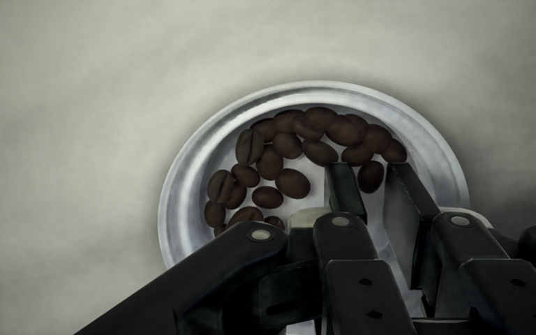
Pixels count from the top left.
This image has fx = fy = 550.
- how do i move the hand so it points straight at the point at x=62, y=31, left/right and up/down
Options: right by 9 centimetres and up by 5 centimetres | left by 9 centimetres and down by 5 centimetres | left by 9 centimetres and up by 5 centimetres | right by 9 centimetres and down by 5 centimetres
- left by 9 centimetres and up by 5 centimetres
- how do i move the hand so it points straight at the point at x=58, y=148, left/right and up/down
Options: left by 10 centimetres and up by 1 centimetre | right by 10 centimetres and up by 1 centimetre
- left by 10 centimetres and up by 1 centimetre
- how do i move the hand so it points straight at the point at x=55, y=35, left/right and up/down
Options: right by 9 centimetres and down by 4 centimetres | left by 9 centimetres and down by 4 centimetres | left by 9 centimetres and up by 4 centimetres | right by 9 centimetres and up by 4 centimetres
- left by 9 centimetres and up by 4 centimetres
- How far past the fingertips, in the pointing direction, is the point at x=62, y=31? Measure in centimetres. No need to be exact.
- 1 centimetre
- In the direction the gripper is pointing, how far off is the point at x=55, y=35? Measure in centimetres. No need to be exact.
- 1 centimetre
